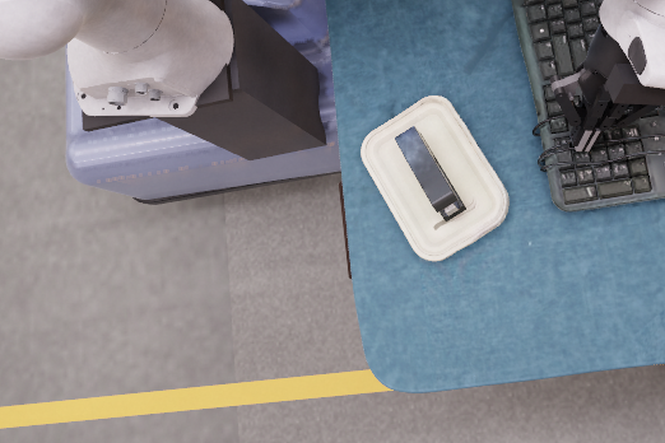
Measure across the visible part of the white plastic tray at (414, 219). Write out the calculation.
Real span ≈ 17.7 cm
Opposite edges: (395, 117), (473, 241)
Apparent span = √((473 − 395)² + (241 − 117)²) = 146 px
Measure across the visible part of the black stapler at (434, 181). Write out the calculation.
Real span ≈ 11.4 cm
Opposite edges: (403, 131), (455, 216)
Apparent span = √((455 − 403)² + (216 − 131)²) = 100 px
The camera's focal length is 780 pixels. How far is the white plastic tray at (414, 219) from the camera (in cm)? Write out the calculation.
Depth = focal length × real span / apparent span = 780 × 17.7 / 146 = 94.6 cm
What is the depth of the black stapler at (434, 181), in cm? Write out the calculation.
Depth = focal length × real span / apparent span = 780 × 11.4 / 100 = 88.9 cm
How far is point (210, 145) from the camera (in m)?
1.36
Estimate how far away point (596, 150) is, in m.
0.86
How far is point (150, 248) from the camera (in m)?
1.78
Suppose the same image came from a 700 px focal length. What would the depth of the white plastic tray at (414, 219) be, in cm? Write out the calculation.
Depth = focal length × real span / apparent span = 700 × 17.7 / 146 = 84.9 cm
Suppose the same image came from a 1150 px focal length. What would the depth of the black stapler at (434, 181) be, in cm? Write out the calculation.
Depth = focal length × real span / apparent span = 1150 × 11.4 / 100 = 131.1 cm
